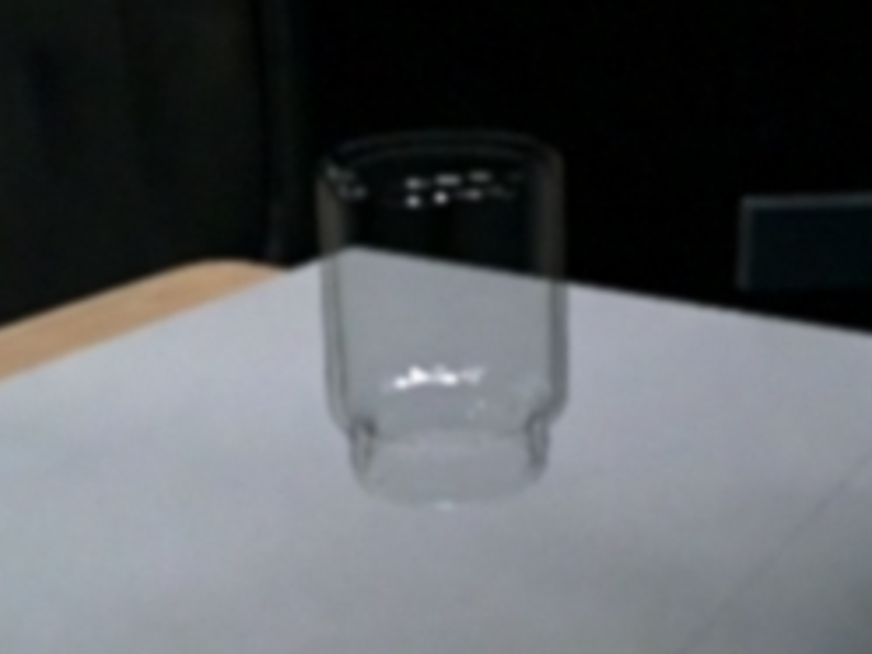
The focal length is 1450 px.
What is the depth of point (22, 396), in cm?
52.6
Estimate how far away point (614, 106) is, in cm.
156.4
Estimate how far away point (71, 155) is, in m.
2.111
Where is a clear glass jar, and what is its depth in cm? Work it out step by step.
Location: (414, 396)
Edges: (437, 133), (456, 506)
Size in pixels = √((456 - 437)² + (506 - 133)²) = 373 px
True size ≈ 11.6 cm
Depth = focal length · true size / size in pixels = 1450 · 11.6 / 373 = 45.1 cm
